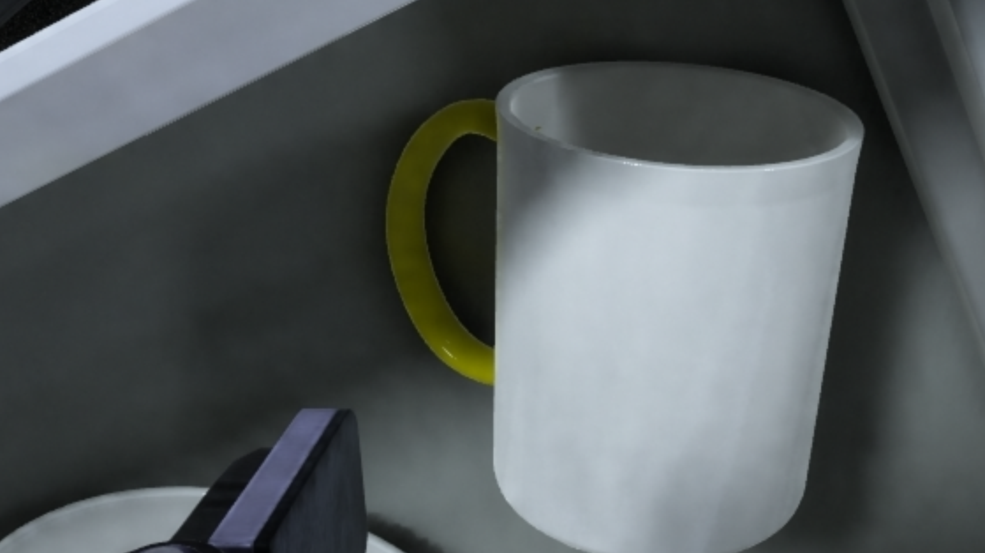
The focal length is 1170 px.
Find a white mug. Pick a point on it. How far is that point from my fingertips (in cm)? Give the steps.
Where the fingertips would meet: pixel (683, 435), depth: about 16.7 cm
White mug: pixel (666, 305), depth: about 24.0 cm
Ahead = object depth - fingertip depth = 24.0 - 16.7 = 7.3 cm
Right of the fingertips: about -0.1 cm
Down from the fingertips: about -2.0 cm
Total distance = sqrt(ahead^2 + right^2 + down^2) = sqrt(7.3^2 + (-0.1)^2 + (-2.0)^2) = 7.6 cm
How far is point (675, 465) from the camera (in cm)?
25.8
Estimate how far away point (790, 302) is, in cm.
25.0
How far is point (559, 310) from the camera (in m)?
0.249
